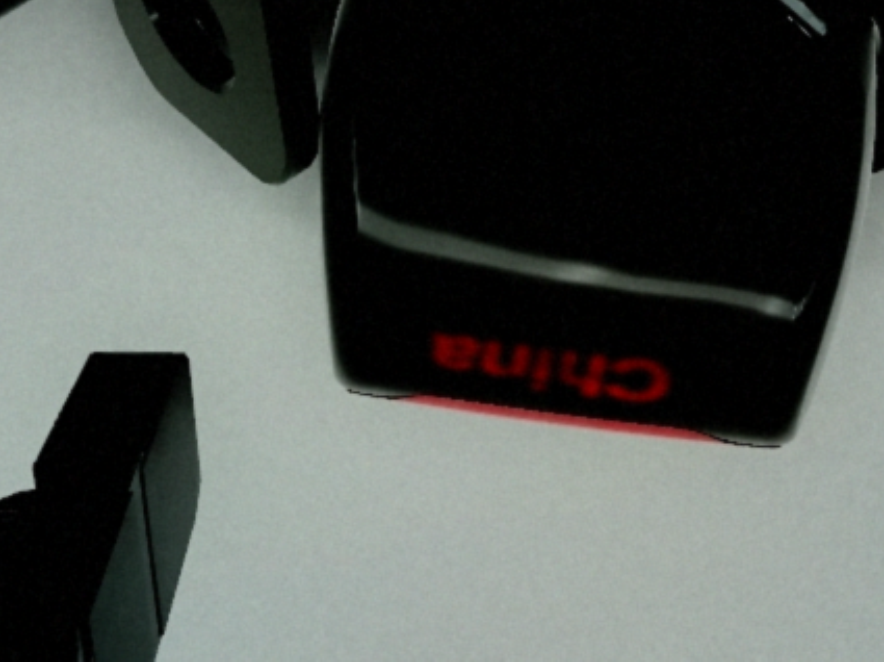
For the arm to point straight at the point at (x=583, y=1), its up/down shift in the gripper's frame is 3.6 cm up.
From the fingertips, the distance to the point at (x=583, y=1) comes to 3.7 cm.
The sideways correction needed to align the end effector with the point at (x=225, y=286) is 3.9 cm to the left.
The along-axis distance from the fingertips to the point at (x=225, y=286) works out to 4.0 cm.
